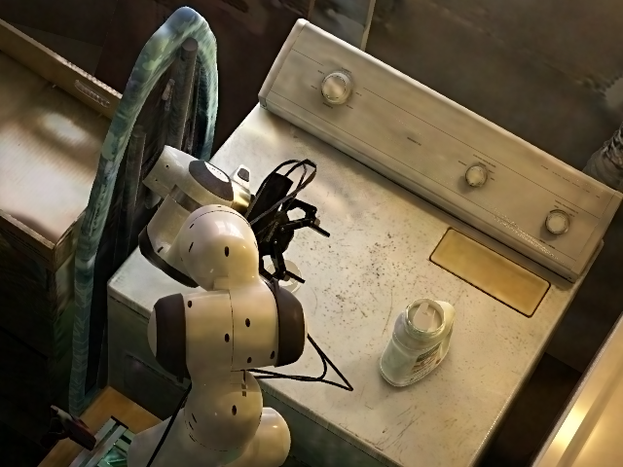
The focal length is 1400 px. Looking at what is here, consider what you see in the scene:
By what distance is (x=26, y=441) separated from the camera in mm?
3401

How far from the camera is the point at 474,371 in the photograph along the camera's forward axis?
8.458 feet

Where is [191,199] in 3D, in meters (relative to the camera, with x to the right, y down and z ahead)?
(-0.191, -0.053, 2.225)

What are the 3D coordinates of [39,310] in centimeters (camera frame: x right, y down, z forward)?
(-54.4, 15.5, 279.5)

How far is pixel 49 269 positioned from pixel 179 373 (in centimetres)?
77.4

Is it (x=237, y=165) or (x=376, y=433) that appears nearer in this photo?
(x=376, y=433)

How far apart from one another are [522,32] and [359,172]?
1.498ft

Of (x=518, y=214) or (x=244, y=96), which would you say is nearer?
(x=518, y=214)

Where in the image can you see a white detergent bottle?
(431, 333)

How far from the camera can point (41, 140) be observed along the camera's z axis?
8.960ft

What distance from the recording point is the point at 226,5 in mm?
3169

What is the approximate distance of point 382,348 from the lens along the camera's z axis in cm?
258.4

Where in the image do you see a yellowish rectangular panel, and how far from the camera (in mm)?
[496, 269], 2696 mm

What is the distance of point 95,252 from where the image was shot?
8.687 feet

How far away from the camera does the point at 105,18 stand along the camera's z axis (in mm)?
3590

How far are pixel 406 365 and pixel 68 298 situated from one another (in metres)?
0.739

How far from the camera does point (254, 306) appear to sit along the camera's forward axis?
189.8 centimetres

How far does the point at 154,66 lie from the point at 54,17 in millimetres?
1547

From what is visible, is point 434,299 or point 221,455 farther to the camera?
point 434,299
